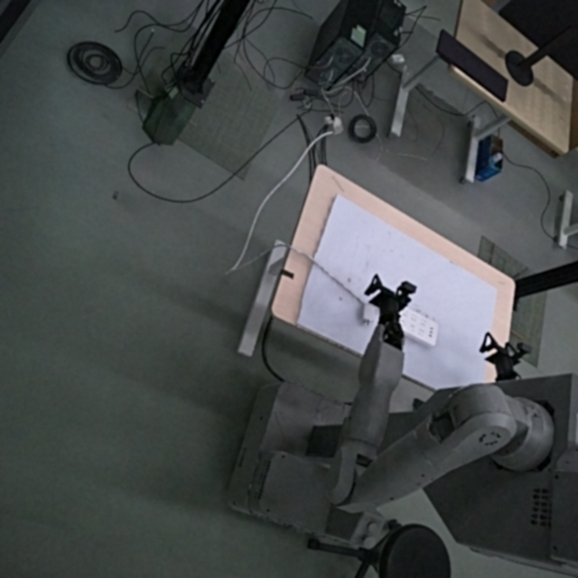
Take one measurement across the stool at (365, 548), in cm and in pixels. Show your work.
Real size ≈ 54.8 cm
Edges: (308, 548), (447, 548)
Size in the image = 447 - 308 = 139 px
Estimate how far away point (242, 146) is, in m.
2.510
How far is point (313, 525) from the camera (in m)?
1.729
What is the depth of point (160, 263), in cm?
218.2
